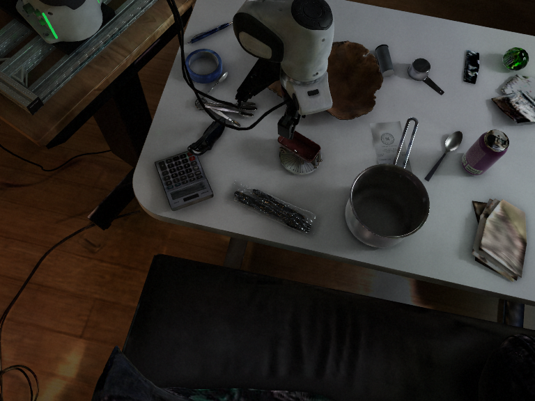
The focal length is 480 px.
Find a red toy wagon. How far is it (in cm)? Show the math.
Location: (308, 146)
Edge pixels: (296, 155), (307, 137)
Size in the image = √((307 − 296)² + (155 − 137)²) = 21 px
Physical size ≈ 5.2 cm
Distance = focal length × physical size ÷ size in the image = 480 × 5.2 ÷ 21 = 118.9 cm
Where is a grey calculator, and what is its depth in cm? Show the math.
Location: (180, 173)
Edge pixels: (163, 187), (203, 172)
Size in the image = √((203 − 163)² + (187 − 172)²) = 43 px
Physical size ≈ 10.1 cm
Distance = focal length × physical size ÷ size in the image = 480 × 10.1 ÷ 43 = 112.7 cm
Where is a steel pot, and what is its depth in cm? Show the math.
Location: (373, 218)
Edge pixels: (372, 165), (428, 215)
Size in the image = √((428 − 372)² + (215 − 165)²) = 75 px
Physical size ≈ 15.9 cm
Distance = focal length × physical size ÷ size in the image = 480 × 15.9 ÷ 75 = 101.8 cm
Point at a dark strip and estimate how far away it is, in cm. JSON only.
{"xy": [469, 70], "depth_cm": 128.4}
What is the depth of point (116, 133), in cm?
158.4
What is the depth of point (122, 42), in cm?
125.8
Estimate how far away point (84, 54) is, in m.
1.197
